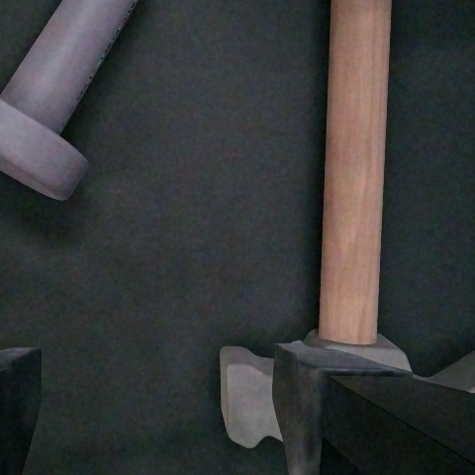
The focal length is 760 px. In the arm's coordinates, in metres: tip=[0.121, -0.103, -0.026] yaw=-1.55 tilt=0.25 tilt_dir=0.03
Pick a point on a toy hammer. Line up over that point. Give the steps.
Toy hammer: pixel (355, 108)
Spot straight below the gripper: (157, 283)
Error right in the picture ~ 0.045 m
Error up in the picture ~ 0.044 m
Picture right, in the arm's axes = (cos(yaw), sin(yaw)) = (cos(-1.55), sin(-1.55)) = (0.021, -1.000)
Picture up, in the arm's axes = (-sin(yaw), cos(yaw)) = (1.000, 0.021)
Move = error right * picture right + error up * picture up = 0.045 * (0.021, -1.000) + 0.044 * (1.000, 0.021) = (0.045, -0.044) m
New position = tip + move = (0.121, -0.103) + (0.045, -0.044) = (0.166, -0.147) m
Distance to move = sqrt(0.045**2 + (-0.044)**2) = 0.063 m
Lined up to begin with (within 0.02 m)? 0.063 >= 0.02, so no
